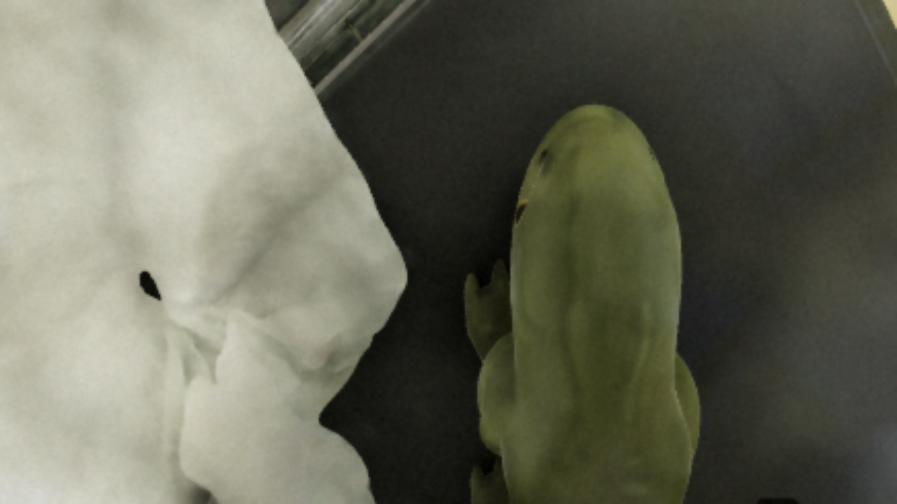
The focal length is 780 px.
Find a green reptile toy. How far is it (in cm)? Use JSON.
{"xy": [610, 486], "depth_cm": 13.9}
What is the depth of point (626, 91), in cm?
15.8
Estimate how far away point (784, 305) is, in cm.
18.4
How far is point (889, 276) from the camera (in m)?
0.181
